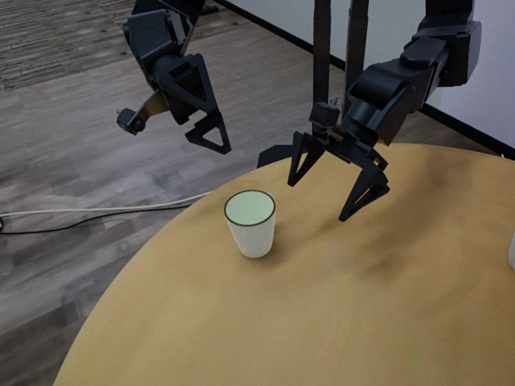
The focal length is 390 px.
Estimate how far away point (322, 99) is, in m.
1.150
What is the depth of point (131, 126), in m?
0.546
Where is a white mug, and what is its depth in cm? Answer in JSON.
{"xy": [245, 221], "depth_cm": 64.0}
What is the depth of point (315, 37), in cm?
102.2
